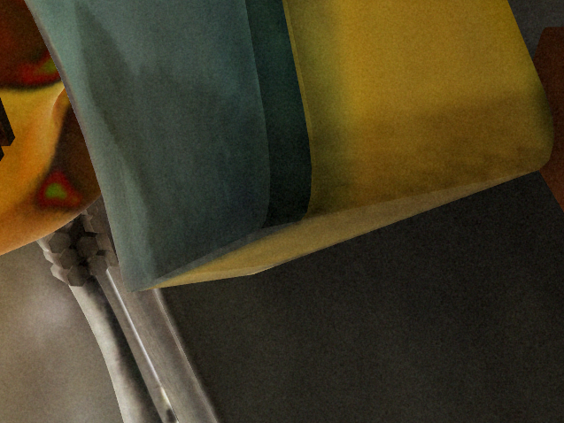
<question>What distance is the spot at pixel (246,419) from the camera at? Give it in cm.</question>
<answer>20.5 cm</answer>
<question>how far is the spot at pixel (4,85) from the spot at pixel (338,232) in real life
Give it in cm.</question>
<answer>8.3 cm</answer>
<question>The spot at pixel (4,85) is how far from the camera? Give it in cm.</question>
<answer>11.0 cm</answer>
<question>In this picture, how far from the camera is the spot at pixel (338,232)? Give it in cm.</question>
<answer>6.0 cm</answer>
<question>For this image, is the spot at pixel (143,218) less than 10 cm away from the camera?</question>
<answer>yes</answer>
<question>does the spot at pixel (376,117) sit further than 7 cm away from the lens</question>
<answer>no</answer>
